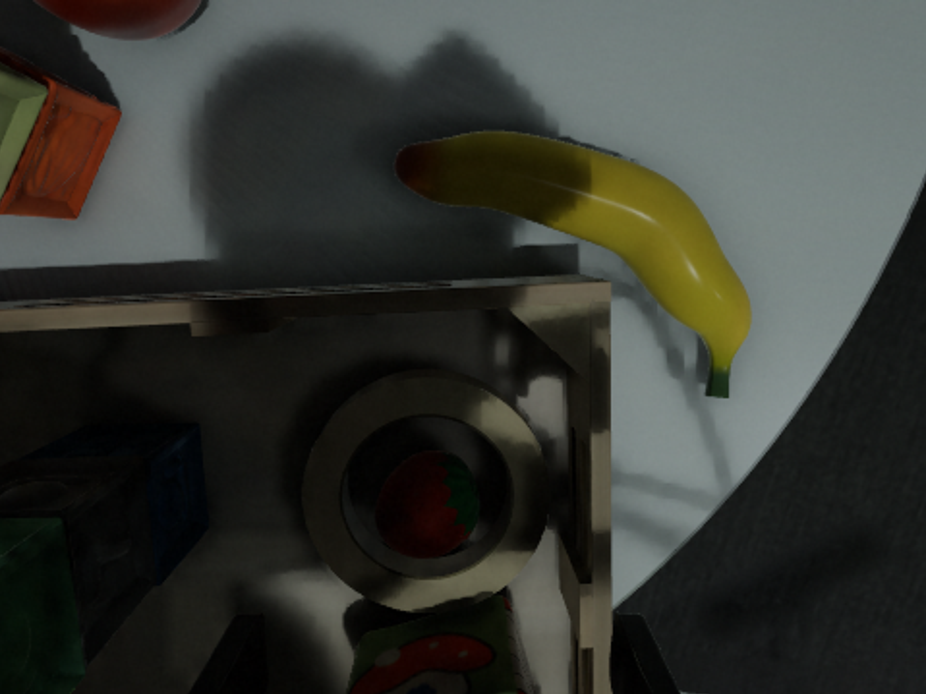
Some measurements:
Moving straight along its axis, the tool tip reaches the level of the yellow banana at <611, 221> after 10.8 centimetres.
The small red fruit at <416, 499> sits 26.7 centimetres from the camera.
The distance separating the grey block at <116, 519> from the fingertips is 13.4 centimetres.
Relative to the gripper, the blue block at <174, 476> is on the left.
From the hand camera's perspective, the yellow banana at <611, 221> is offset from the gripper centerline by 10.4 centimetres up.
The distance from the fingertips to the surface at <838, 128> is 27.4 centimetres.
